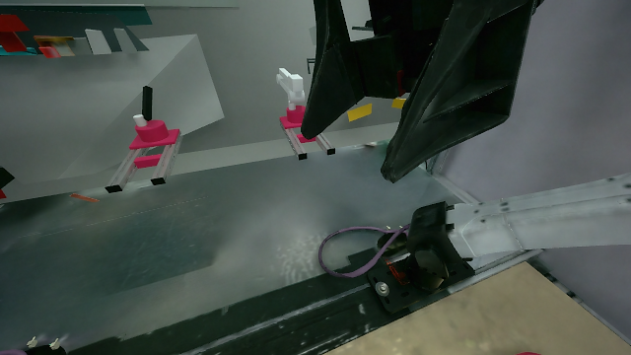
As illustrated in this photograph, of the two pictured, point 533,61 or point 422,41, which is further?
point 533,61

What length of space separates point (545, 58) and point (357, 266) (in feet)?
1.738

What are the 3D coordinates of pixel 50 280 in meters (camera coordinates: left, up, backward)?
(0.481, -0.187, -0.376)

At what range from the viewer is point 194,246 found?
1.431ft

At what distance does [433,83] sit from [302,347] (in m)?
0.373

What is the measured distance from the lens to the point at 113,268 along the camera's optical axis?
0.395 meters

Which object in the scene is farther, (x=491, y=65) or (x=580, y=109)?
(x=580, y=109)

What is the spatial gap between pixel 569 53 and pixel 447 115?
1.548 feet

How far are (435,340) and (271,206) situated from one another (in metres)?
0.406

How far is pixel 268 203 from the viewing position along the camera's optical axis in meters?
0.537

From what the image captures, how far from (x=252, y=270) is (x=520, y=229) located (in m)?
0.407

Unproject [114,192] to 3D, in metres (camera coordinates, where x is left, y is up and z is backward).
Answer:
(0.543, -0.041, -0.559)

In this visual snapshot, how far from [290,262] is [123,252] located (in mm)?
341

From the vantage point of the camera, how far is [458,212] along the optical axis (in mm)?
292

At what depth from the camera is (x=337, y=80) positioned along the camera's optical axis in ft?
0.602

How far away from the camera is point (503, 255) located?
43.4 cm

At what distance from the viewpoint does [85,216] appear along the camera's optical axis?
19.42 inches

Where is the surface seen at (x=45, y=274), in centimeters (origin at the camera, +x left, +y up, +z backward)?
(50.1, -18.0, -38.4)

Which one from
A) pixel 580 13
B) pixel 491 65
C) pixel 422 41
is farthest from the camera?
pixel 580 13

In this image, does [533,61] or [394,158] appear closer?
[394,158]

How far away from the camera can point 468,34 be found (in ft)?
0.285

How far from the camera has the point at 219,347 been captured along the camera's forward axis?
307mm

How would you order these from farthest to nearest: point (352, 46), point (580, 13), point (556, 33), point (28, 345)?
point (556, 33)
point (580, 13)
point (28, 345)
point (352, 46)
